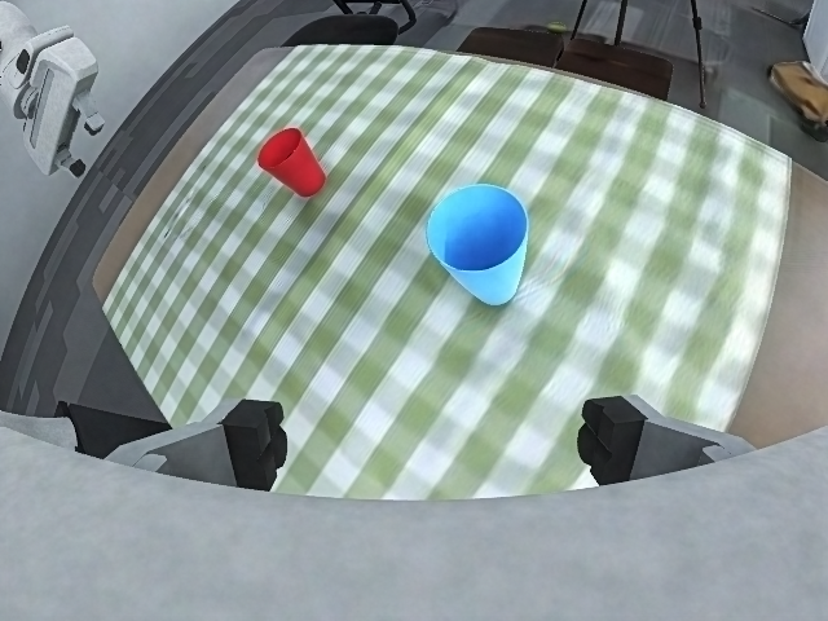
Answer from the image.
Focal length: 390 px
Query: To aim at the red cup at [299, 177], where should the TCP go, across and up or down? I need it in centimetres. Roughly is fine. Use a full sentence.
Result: Aligning the claw with the red cup at [299, 177] in the tool frame takes 15 cm left and 12 cm up.
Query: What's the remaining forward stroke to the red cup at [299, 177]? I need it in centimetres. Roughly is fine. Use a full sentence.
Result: Along the tool axis, the red cup at [299, 177] sits beyond the tool tip by 39 cm.
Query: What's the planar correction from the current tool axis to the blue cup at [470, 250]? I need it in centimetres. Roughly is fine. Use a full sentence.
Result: The sideways and vertical offset from the gripper's axis to the blue cup at [470, 250] is 5 cm right and 3 cm up.
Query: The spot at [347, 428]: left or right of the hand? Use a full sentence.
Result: To bring the tool in line with the spot at [347, 428], nudge it left.
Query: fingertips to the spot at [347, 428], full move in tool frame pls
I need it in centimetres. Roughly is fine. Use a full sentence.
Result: Measured from the fingertips in the tool frame, the spot at [347, 428] lies 7 cm left, 14 cm down and 25 cm forward.
